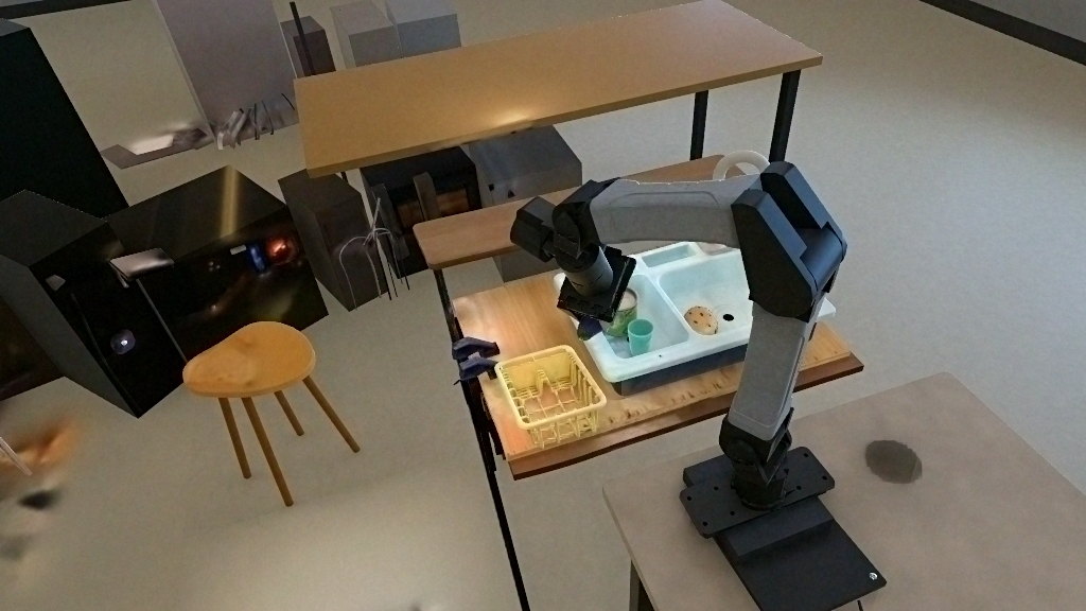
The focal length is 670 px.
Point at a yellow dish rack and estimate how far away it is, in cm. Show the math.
Position in the image: (535, 368)
Endpoints: (511, 409), (594, 381)
Apparent size = sqrt((594 - 511)**2 + (409 - 381)**2) = 88 px
Actual size ~ 13.2 cm
Depth = focal length * actual size / apparent size = 670 * 13.2 / 88 = 100.5 cm
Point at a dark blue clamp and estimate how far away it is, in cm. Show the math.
Position in the image: (459, 346)
Endpoints: (451, 351), (497, 344)
Apparent size = sqrt((497 - 451)**2 + (351 - 344)**2) = 47 px
Actual size ~ 8.3 cm
Depth = focal length * actual size / apparent size = 670 * 8.3 / 47 = 118.3 cm
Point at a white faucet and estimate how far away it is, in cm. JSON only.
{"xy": [730, 160], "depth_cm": 109.0}
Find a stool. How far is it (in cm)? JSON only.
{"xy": [269, 366], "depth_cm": 160.3}
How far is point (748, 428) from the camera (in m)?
0.789
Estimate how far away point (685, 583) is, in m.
0.851
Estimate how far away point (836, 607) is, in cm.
80.8
